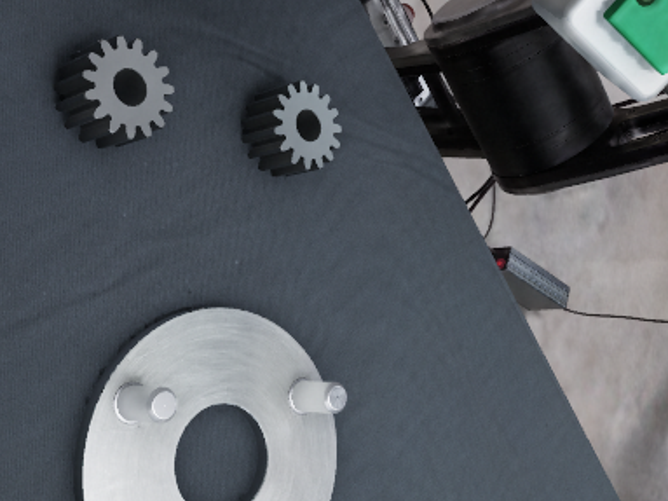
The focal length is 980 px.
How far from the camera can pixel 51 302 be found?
39.8 cm

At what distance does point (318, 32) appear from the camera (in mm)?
508

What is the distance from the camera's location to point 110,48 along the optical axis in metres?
0.40

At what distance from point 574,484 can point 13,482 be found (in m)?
0.38

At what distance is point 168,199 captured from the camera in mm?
440

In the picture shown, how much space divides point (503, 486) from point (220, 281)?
23.4 centimetres

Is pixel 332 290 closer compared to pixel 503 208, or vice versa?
pixel 332 290

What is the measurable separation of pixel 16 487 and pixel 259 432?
0.381ft

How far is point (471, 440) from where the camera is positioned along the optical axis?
0.56m

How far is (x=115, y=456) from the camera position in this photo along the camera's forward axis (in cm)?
40.3

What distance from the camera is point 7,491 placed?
380 millimetres

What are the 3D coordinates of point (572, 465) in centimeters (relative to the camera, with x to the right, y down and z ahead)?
(15.4, 13.8, 62.8)

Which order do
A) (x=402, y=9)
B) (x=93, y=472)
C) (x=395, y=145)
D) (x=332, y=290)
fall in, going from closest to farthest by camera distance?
1. (x=93, y=472)
2. (x=332, y=290)
3. (x=395, y=145)
4. (x=402, y=9)

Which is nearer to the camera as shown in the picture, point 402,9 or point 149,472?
point 149,472

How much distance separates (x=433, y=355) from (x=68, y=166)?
0.23 m

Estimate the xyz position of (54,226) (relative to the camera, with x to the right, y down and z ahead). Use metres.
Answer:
(-0.114, -0.010, 0.402)

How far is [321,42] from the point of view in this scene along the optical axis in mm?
510
